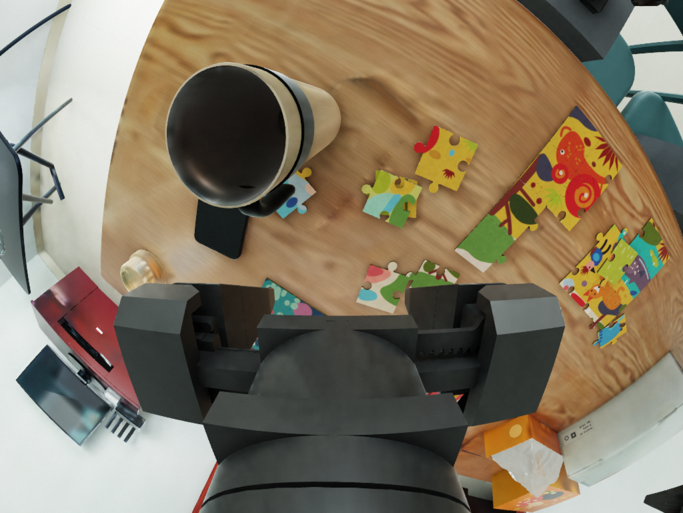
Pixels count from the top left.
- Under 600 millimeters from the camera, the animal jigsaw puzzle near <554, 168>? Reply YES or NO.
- YES
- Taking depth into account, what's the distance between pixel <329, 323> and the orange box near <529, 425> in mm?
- 604 millimeters
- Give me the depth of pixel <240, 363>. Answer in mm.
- 103 millimeters
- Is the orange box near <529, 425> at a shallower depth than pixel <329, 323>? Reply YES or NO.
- NO
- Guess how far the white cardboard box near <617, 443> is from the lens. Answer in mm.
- 330 millimeters
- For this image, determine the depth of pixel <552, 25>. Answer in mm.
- 211 millimeters
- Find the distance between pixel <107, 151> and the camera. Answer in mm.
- 1220 millimeters
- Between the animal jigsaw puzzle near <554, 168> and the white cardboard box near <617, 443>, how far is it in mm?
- 596 millimeters
